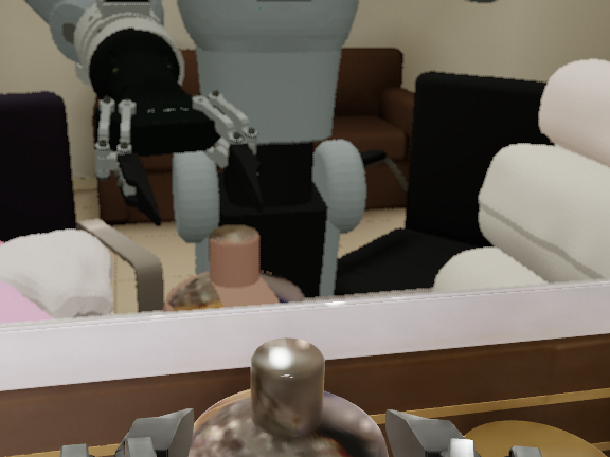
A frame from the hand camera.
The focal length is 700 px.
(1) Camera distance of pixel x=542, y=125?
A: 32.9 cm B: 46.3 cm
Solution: A
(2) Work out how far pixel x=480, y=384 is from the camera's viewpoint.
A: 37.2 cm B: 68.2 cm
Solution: A
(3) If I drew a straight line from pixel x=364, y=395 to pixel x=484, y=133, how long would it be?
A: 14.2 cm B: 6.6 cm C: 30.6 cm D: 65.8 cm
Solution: A
